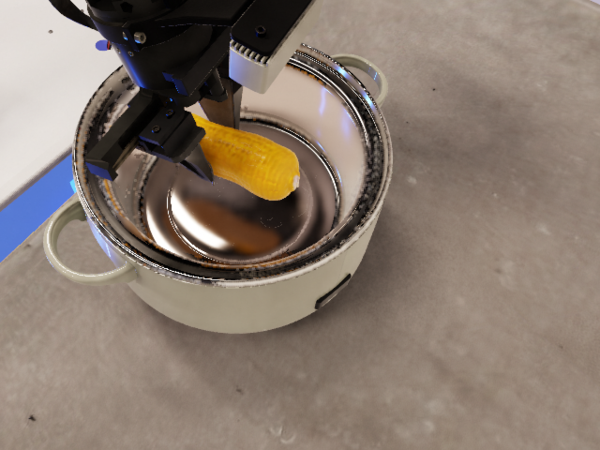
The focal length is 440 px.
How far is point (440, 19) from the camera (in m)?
0.63
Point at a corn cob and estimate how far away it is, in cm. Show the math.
Position in the image: (219, 143)
Endpoints: (230, 180), (253, 133)
Size in pixels = sqrt((253 - 230)**2 + (180 - 133)**2) = 52 px
Physical size ~ 4.0 cm
Depth = focal length * physical size / size in pixels = 440 * 4.0 / 52 = 33.8 cm
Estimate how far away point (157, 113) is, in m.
0.26
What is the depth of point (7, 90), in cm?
48.7
